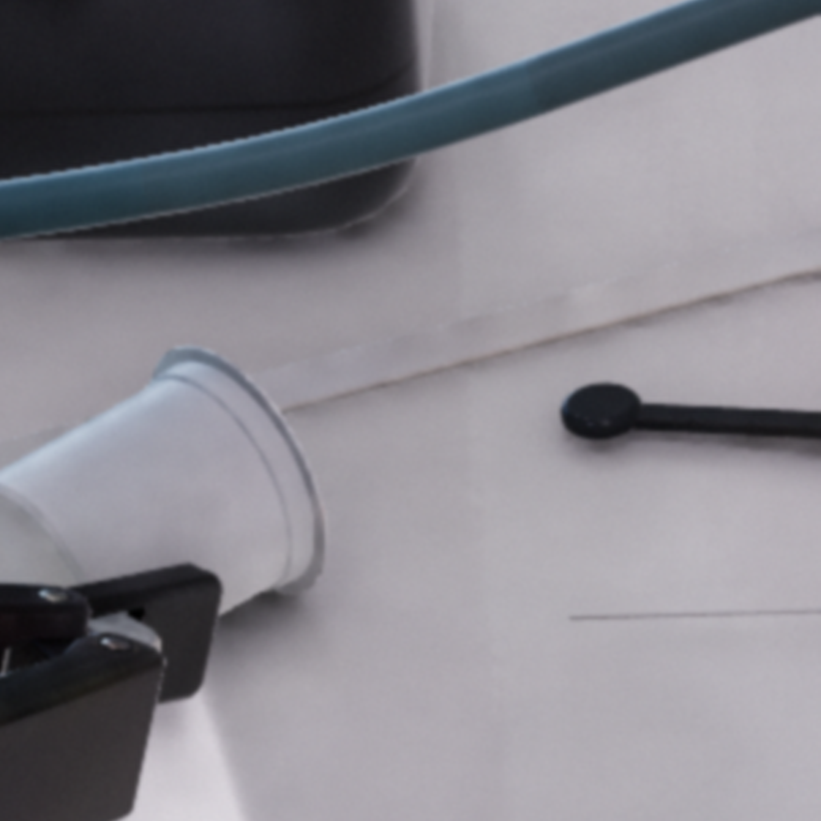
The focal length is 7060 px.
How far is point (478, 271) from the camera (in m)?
1.250
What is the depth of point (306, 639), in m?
1.165
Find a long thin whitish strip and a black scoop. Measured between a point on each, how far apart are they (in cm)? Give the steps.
Long thin whitish strip: at (336, 375), depth ≈ 122.3 cm
Black scoop: at (582, 410), depth ≈ 120.3 cm
Difference across the image ≈ 4.1 cm
Depth difference = 122.3 - 120.3 = 2.0 cm
Straight-line distance = √(difference across the image² + depth difference²) = √(4.1² + 2.0²) = 4.6 cm
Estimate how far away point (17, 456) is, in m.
1.212
